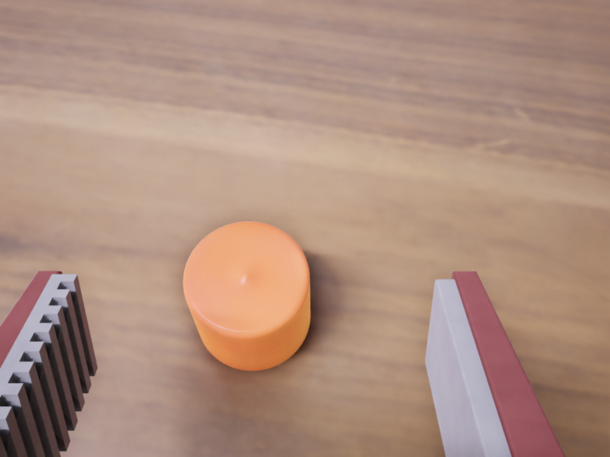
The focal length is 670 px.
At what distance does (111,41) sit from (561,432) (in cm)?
16.2

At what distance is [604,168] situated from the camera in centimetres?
18.1

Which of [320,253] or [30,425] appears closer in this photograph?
[30,425]

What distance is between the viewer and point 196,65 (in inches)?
7.77

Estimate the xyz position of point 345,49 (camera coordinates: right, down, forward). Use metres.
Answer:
(0.012, -0.053, 0.200)

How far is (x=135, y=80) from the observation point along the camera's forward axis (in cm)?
19.5

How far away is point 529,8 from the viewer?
20.8 cm

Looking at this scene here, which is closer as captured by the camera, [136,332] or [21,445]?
[21,445]

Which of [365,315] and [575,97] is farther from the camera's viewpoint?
[575,97]

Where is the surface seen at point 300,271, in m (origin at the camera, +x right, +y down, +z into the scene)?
(-0.001, 0.009, 0.141)

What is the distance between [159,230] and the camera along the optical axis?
0.173 meters

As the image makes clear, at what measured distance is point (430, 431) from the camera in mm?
150

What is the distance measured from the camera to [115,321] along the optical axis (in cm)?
16.2

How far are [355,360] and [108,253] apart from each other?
67 mm

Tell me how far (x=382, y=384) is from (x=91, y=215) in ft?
0.281

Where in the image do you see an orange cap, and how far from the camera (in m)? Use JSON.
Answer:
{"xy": [248, 297], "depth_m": 0.139}

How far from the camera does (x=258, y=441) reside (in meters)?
0.149

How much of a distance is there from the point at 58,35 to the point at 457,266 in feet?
0.444
